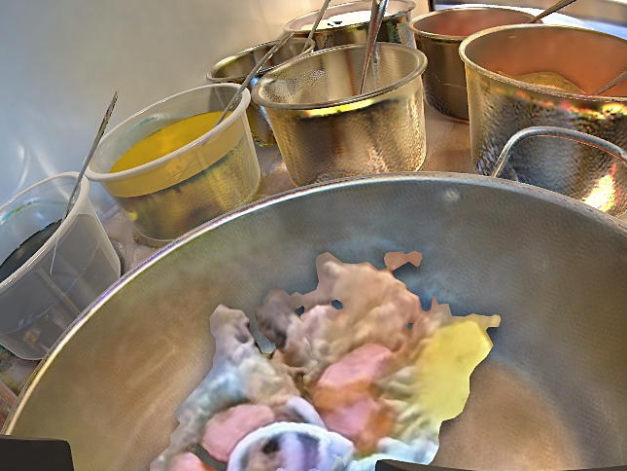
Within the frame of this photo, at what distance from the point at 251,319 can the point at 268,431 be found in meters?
0.070

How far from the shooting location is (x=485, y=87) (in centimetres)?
24.8

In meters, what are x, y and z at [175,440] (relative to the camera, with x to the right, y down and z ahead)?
(-0.075, 0.114, 0.191)

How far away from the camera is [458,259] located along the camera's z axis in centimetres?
21.2

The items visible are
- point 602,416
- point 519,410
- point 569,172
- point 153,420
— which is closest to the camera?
point 602,416

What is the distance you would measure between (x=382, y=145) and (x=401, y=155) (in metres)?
0.024

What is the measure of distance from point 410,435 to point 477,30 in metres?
0.483

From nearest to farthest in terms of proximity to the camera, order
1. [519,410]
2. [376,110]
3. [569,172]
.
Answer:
[519,410]
[569,172]
[376,110]

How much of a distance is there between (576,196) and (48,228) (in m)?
0.488

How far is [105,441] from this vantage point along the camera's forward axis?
0.173m

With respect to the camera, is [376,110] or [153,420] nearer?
[153,420]

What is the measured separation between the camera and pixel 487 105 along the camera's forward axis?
25.6cm

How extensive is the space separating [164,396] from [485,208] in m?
0.207

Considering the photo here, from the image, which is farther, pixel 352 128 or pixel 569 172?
pixel 352 128

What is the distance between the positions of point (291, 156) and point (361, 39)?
203 mm

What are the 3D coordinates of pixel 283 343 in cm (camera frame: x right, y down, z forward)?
(-1.7, 6.2, 22.3)

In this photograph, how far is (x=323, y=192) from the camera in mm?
226

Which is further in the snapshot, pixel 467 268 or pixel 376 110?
pixel 376 110

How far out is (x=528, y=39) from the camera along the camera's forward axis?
0.315 meters

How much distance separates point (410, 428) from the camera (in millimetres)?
170

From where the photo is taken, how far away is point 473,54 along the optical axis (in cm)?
30.7

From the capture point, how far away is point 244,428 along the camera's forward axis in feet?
0.625

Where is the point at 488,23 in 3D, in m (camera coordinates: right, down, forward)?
(0.229, -0.270, 0.427)
